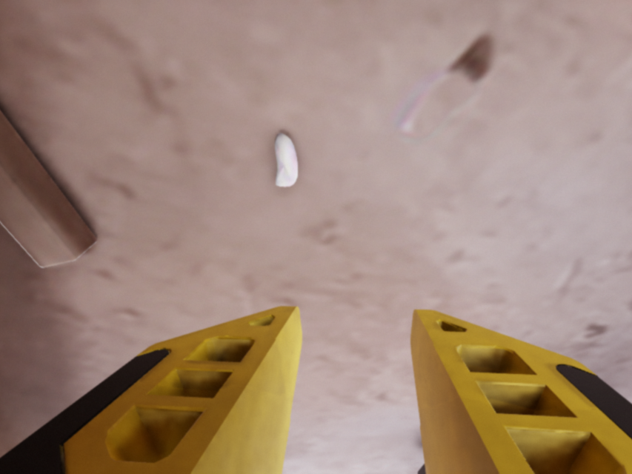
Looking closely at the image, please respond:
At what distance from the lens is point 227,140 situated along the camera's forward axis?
164 millimetres

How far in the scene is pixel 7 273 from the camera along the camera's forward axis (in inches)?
8.92

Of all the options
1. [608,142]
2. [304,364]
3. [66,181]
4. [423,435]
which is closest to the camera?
[423,435]

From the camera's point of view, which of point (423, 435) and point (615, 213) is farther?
point (615, 213)

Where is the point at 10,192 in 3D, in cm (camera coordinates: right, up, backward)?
(-14.1, 2.0, -16.7)

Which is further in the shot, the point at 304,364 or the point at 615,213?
the point at 304,364

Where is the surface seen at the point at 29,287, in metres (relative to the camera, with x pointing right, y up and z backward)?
(-0.184, -0.033, -0.231)

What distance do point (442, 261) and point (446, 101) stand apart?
84mm

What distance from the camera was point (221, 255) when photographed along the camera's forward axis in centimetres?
20.1

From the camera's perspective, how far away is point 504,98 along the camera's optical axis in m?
0.142

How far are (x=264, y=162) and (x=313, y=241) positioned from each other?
50mm

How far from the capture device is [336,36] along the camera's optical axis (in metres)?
0.137

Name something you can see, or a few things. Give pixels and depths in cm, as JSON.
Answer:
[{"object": "small white scrap", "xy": [287, 174], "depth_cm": 16.4}]

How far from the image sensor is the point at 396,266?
0.633 ft

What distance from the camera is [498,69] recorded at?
5.37 inches

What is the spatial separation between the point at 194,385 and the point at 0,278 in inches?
9.51

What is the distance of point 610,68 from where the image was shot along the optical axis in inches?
5.20
